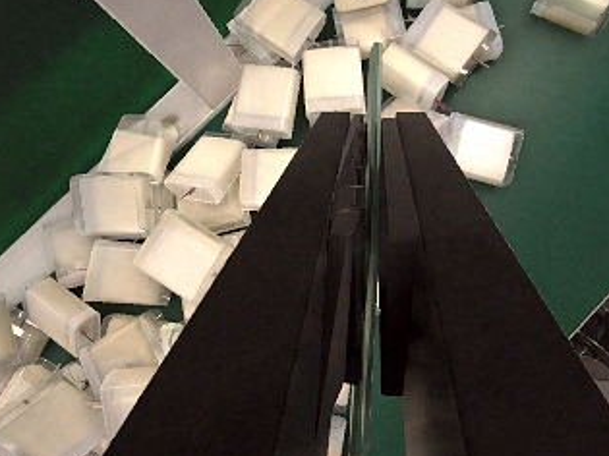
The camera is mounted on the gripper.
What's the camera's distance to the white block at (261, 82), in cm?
24.8 cm
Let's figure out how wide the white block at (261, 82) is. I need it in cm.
4.2 cm
